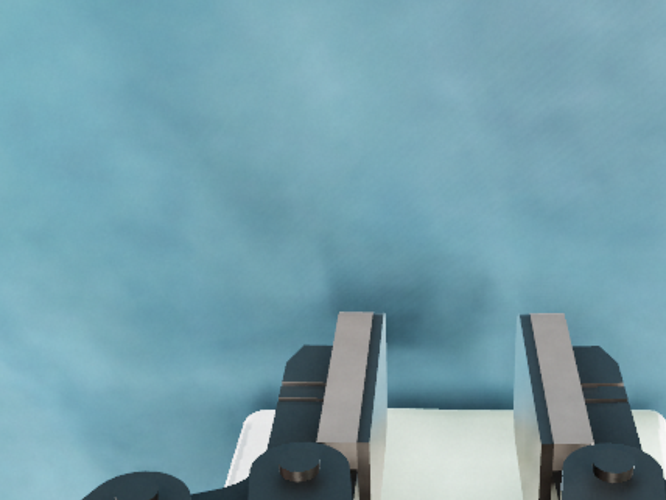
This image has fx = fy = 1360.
How much deeper does the spot at column 52, row 278 sit in the image than the spot at column 386, row 70? around 1.1 inches
Could you estimate how far the spot at column 290, row 318 is from the camera? around 8.5 inches
I need to know which is nearer the camera, the spot at column 658, row 379 or the spot at column 140, row 35. the spot at column 140, row 35
Could you work out the distance between the spot at column 655, row 411 and the spot at column 290, row 318? around 2.5 inches
